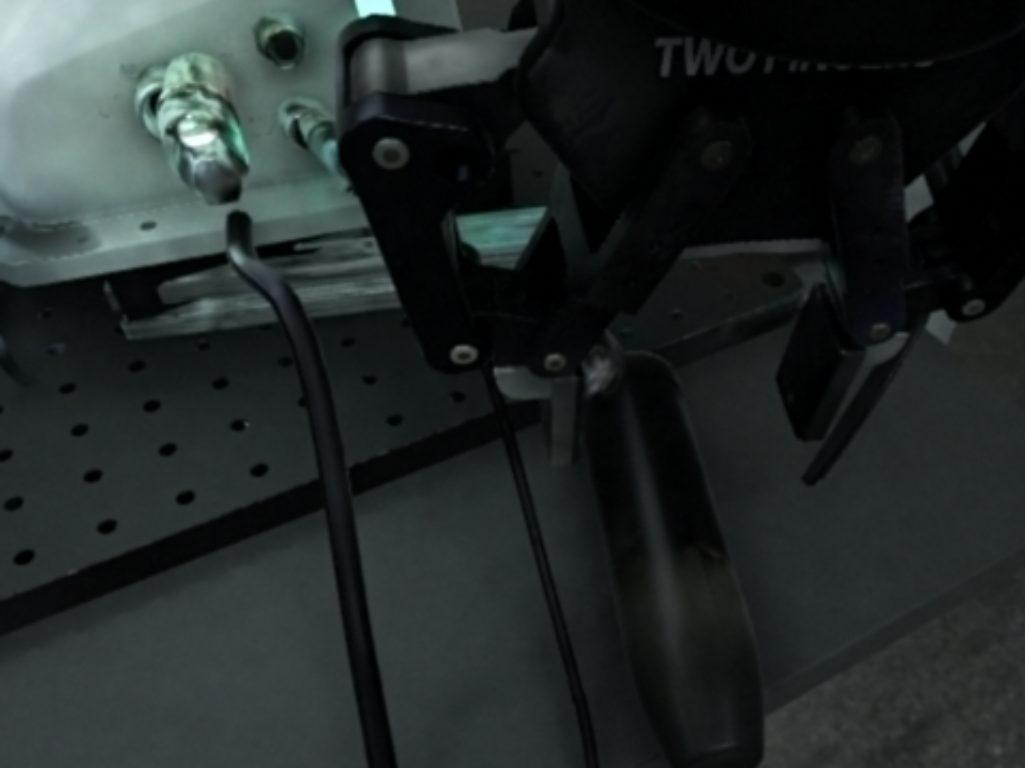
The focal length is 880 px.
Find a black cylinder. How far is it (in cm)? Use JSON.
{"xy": [707, 696], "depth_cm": 23.5}
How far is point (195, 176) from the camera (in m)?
0.257
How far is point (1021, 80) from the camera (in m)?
0.143
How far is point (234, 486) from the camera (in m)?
0.303
